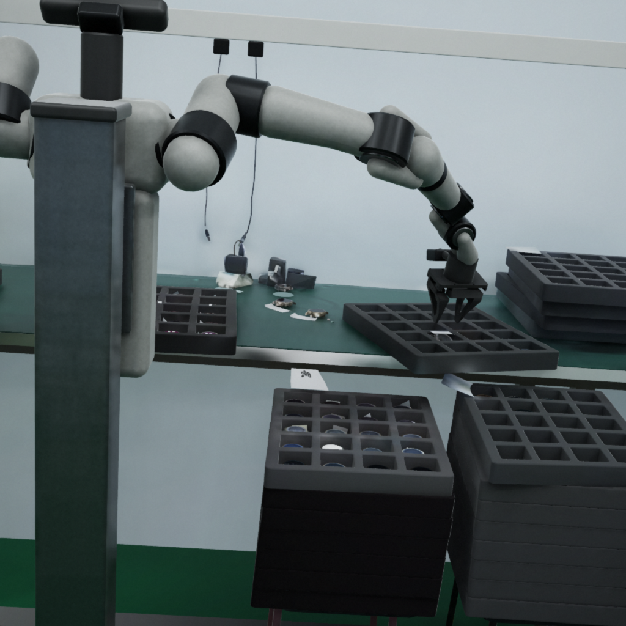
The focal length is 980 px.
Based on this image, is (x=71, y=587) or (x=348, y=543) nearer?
(x=71, y=587)

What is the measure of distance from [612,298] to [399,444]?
1.977 ft

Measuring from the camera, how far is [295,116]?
4.834 feet

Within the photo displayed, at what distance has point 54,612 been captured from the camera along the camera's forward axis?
1424 millimetres

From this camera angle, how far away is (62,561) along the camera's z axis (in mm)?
1403

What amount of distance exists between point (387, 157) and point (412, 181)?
3.09 inches

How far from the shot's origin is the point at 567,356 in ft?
6.451

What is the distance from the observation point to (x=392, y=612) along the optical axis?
1590 mm

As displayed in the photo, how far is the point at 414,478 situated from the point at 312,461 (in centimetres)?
16.3

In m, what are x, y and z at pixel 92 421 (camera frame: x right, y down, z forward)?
(-0.305, 0.150, 1.348)

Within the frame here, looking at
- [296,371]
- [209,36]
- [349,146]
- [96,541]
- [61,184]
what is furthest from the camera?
[209,36]

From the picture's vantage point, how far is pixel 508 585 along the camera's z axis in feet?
5.230

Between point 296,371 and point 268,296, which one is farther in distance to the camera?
point 268,296

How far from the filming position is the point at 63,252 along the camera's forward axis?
128.5cm

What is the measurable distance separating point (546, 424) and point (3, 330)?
102.6cm

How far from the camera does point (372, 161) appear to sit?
4.944ft

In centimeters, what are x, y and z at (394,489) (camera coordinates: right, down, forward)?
(12.9, 28.0, 154.5)

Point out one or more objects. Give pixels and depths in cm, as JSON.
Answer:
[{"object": "compartment tray", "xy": [530, 267], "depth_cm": 210.4}, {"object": "dark grey tray", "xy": [484, 354], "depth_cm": 181.6}]
